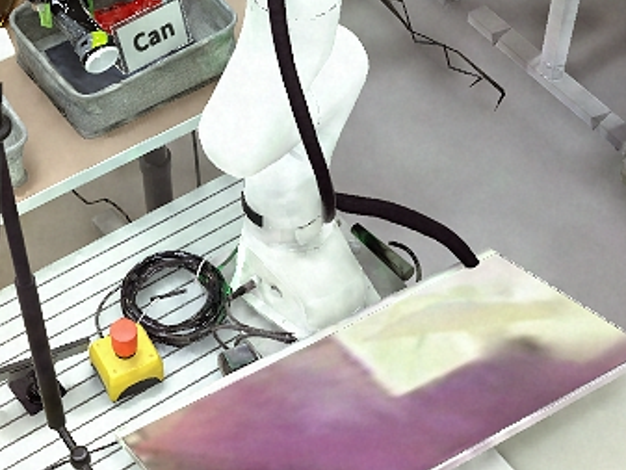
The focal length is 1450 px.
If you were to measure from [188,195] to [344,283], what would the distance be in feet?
1.116

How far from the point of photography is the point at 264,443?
5.890 feet

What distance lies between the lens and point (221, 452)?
5.889ft

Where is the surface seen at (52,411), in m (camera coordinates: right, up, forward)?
(-0.320, -0.217, 1.791)

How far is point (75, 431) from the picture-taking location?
1.937m

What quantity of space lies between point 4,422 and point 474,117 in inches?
65.52

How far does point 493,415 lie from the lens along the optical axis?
5.776 ft

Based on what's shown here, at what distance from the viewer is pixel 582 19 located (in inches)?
139.31

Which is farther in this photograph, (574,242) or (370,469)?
(574,242)

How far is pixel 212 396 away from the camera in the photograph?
1899 mm

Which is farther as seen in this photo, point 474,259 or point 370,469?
point 474,259

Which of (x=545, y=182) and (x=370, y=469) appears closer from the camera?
(x=370, y=469)

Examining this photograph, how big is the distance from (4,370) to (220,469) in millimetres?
315

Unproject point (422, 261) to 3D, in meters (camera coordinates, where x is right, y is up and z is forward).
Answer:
(0.230, -0.054, 3.051)

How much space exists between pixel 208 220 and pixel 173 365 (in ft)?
0.868

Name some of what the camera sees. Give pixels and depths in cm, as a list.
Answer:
- cable coil (181, 259): 207.9 cm
- emergency stop button (121, 378): 193.2 cm
- dark grey box (227, 361): 196.4 cm
- screen (452, 387): 182.2 cm
- crushed can (104, 47): 201.6 cm
- white can sign (134, 39): 214.2 cm

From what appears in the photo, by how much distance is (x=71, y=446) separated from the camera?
1811 mm

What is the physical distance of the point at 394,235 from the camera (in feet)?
10.155
